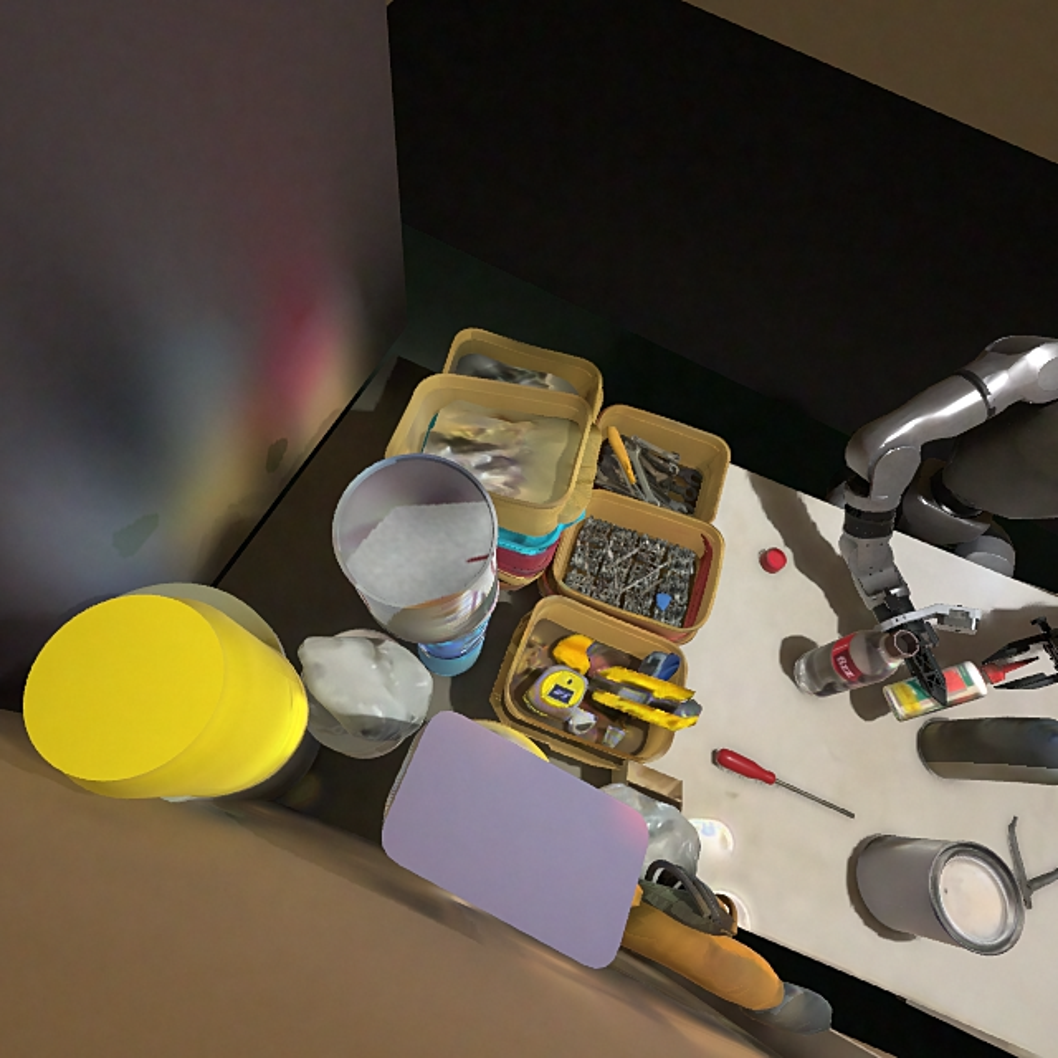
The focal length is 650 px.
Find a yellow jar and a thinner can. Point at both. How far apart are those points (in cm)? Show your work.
Yellow jar: at (151, 683), depth ≈ 36.4 cm
Thinner can: at (528, 858), depth ≈ 39.2 cm
Offset in the image plane ≈ 24.0 cm
Depth offset = 39.2 − 36.4 = 2.8 cm
Straight-line distance = √(offset in the image plane² + depth offset²) = √(24.0² + 2.8²) = 24.2 cm
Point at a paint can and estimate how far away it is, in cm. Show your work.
Pixel: (908, 868)
Opposite edges: (927, 938), (955, 841)
Size in the image = √((955 − 927)² + (938 − 841)²) = 101 px
Actual size ≈ 11.7 cm
Distance = focal length × actual size / size in the image = 650 × 11.7 / 101 = 75.3 cm
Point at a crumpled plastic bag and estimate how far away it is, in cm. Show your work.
Pixel: (354, 698)
Opposite edges: (365, 636), (365, 740)
Size in the image = 740 − 636 = 104 px
Actual size ≈ 9.2 cm
Distance = focal length × actual size / size in the image = 650 × 9.2 / 104 = 57.5 cm
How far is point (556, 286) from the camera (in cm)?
209.0
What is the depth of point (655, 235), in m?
2.236
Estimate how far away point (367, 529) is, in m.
0.536
